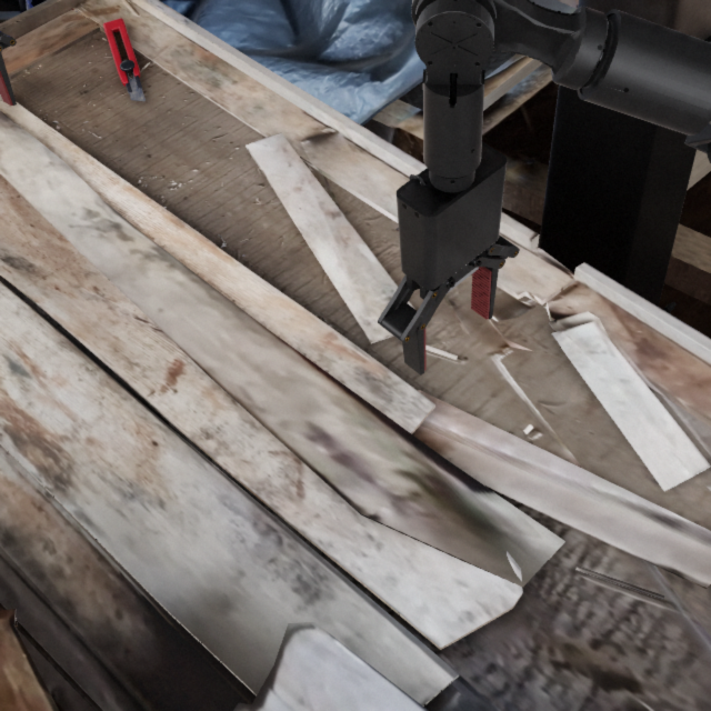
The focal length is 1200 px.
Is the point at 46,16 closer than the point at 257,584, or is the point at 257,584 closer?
the point at 257,584

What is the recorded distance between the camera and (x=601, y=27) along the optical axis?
2.940ft

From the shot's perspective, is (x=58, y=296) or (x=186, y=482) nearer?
(x=186, y=482)

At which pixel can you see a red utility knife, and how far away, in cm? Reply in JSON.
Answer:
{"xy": [120, 53], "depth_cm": 163.5}

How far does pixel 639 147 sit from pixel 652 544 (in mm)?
664

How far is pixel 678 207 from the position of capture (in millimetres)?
1787

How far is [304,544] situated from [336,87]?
1.520 meters

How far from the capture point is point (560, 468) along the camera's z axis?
1.181 metres

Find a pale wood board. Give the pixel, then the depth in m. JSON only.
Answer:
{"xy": [214, 424], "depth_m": 1.219}

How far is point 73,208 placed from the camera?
1.436 metres

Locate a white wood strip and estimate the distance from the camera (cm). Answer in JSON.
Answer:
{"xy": [654, 426], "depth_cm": 120.4}

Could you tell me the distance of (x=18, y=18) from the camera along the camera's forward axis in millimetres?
1663

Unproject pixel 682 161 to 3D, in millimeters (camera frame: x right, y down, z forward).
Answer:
(463, -275, 1703)

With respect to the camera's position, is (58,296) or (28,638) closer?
(28,638)

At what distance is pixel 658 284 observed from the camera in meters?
1.907

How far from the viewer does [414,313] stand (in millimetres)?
1076

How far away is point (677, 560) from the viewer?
110.9 cm

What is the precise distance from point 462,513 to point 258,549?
195 mm

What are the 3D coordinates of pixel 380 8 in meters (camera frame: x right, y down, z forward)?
(0.054, -0.743, 2.576)

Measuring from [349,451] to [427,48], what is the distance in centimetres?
44.6
